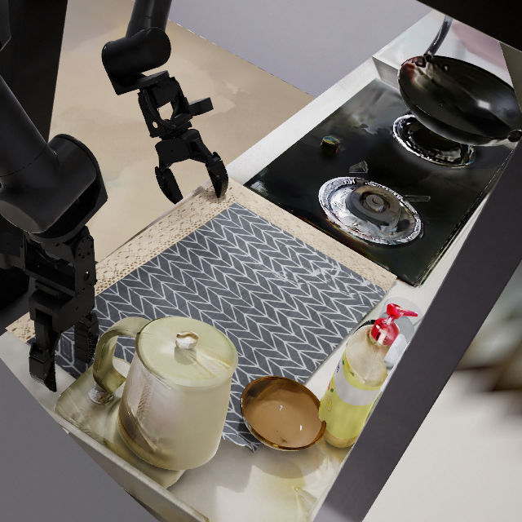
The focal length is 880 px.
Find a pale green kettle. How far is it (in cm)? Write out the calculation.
Pixel: (174, 382)
Endpoints: (144, 459), (175, 316)
Apparent size = √((175 − 144)² + (459 − 316)²) = 146 px
Real size ≈ 20.4 cm
Distance from the camera = focal length × real size ÷ apparent size = 880 × 20.4 ÷ 146 = 123.0 cm
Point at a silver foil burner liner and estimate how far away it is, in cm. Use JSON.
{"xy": [410, 121], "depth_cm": 223.9}
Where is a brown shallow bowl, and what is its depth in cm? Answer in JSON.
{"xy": [279, 434], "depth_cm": 137.6}
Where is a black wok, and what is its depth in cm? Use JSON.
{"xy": [486, 103], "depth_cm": 222.9}
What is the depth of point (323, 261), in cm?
173.0
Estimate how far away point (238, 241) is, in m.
1.71
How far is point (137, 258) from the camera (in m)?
1.59
